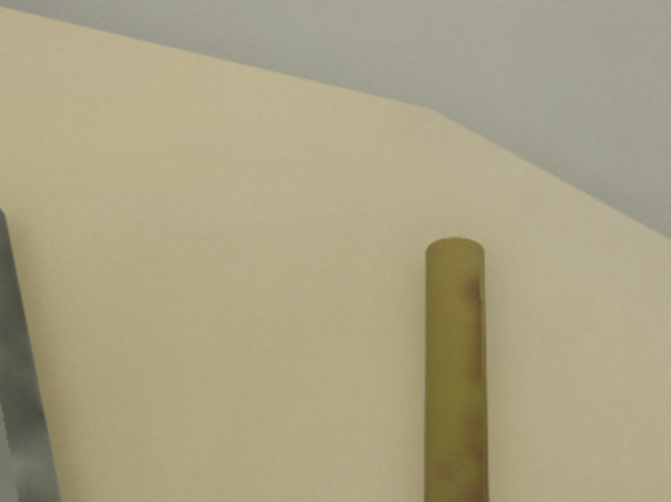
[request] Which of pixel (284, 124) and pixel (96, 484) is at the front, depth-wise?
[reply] I'd say pixel (96, 484).
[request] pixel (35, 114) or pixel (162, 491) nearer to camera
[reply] Pixel (162, 491) is in front.
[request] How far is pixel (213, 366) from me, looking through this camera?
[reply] Maybe 135 mm.
